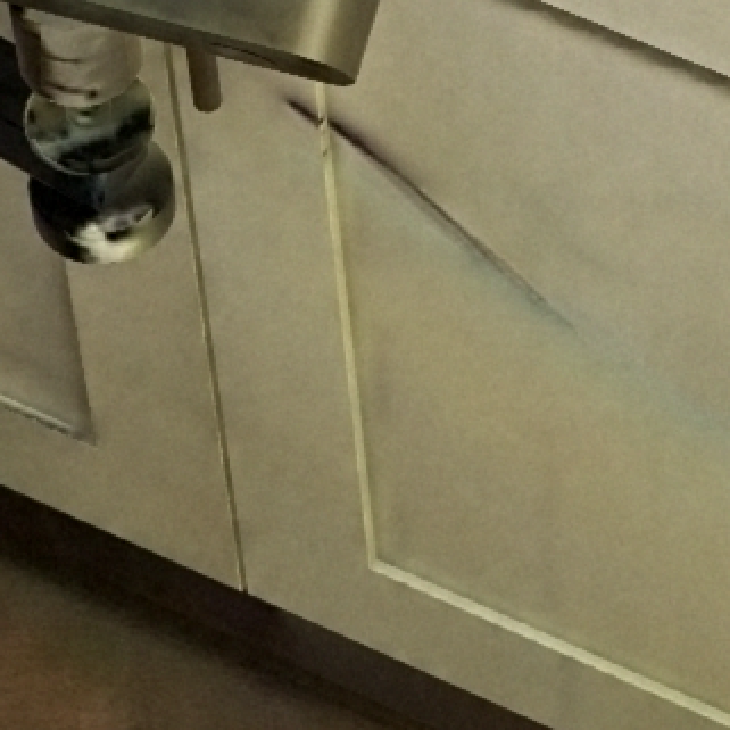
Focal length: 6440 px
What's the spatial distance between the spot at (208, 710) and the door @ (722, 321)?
Approximately 0.54 meters.
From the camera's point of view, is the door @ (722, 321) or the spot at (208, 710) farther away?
The farther one is the spot at (208, 710).
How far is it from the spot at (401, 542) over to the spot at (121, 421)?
Approximately 0.13 meters.
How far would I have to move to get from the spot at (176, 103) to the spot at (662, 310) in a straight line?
The distance is about 0.21 meters.
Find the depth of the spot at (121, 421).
The camera is 2.73 meters from the spot at (121, 421).
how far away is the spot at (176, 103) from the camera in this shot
2.52 meters, roughly.
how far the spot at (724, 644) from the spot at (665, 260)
Approximately 0.26 meters.
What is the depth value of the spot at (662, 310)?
The depth is 2.45 meters.
